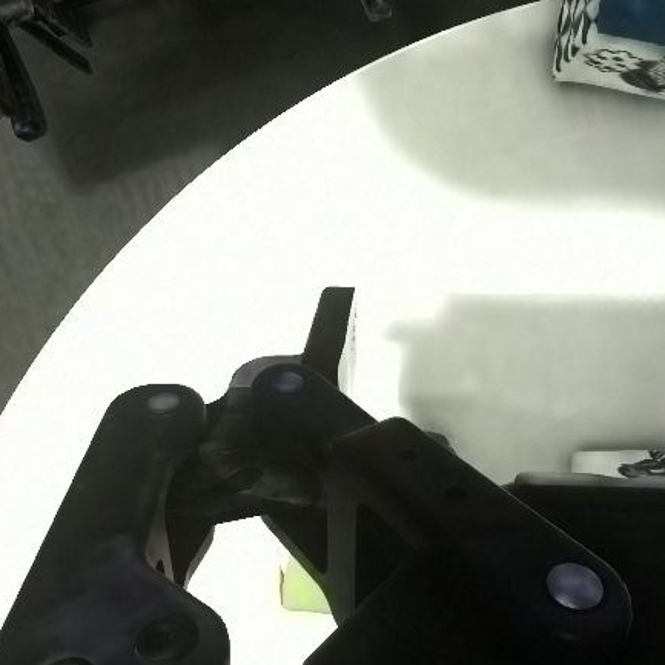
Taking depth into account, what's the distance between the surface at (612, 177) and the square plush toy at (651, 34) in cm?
10.3 cm

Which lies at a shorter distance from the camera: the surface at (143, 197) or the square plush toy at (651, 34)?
the square plush toy at (651, 34)

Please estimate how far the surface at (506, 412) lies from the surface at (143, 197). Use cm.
87.6 cm

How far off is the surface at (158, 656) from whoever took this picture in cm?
7.4 cm

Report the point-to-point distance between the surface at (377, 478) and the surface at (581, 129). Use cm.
37.3 cm

